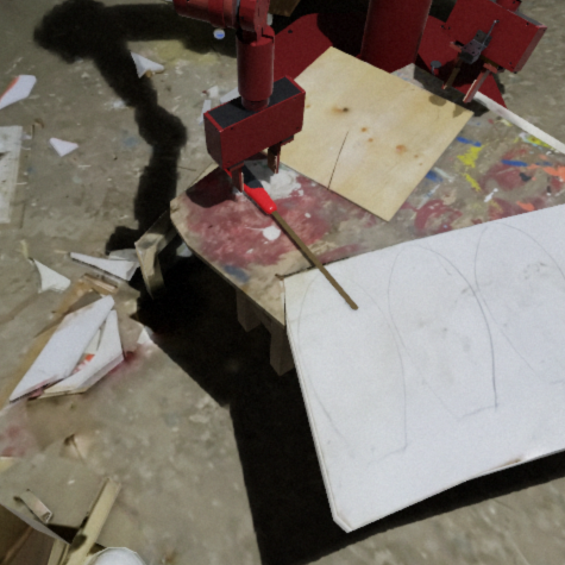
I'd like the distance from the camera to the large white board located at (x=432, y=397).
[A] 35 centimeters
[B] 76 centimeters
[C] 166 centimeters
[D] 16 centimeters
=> B
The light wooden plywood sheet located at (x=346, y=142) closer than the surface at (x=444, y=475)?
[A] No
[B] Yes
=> A
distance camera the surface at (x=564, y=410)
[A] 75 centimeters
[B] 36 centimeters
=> A
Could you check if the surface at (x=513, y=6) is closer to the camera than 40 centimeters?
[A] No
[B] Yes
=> A
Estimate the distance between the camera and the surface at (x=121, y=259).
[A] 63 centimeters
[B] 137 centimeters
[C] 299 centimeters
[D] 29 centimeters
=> B
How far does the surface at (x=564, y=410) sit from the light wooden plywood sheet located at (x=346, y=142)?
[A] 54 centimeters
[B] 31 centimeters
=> A
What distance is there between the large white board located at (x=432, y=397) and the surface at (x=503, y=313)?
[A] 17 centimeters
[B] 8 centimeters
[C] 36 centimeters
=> A
